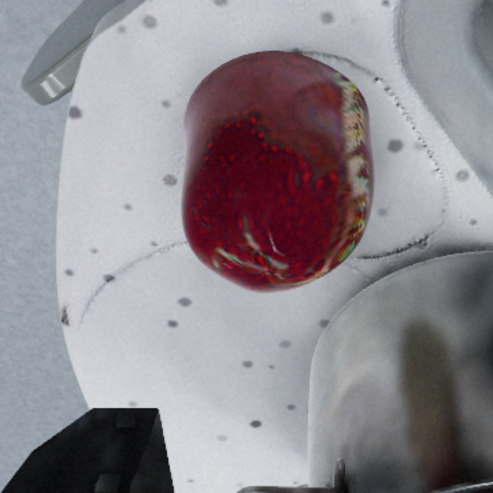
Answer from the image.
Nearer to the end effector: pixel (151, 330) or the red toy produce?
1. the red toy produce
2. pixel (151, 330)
1

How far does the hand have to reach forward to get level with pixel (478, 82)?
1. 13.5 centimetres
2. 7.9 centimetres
2

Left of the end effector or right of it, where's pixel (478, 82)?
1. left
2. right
2

